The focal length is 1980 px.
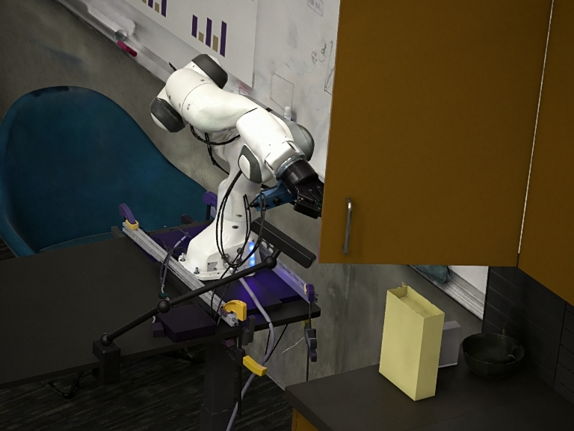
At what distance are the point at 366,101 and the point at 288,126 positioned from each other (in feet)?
1.282

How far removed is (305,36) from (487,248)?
1732 mm

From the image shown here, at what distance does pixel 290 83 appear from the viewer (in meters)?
6.158

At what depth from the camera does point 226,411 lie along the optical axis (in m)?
5.476

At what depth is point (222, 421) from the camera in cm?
548.2

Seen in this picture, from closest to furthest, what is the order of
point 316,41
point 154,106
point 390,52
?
point 390,52, point 154,106, point 316,41

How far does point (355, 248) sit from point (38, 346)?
3.052 feet

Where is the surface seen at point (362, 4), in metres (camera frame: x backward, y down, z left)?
(-4.180, -0.445, -0.158)

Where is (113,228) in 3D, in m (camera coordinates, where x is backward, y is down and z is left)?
(-5.572, 0.037, 0.488)

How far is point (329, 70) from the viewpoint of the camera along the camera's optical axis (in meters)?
5.945

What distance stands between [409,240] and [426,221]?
0.188 feet

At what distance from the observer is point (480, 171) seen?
437.9cm

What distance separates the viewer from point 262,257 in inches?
210.45

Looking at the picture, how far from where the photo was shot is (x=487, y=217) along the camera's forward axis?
4430mm

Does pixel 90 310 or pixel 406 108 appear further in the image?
pixel 90 310

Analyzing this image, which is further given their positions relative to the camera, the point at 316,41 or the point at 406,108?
the point at 316,41

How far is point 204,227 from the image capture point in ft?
18.089
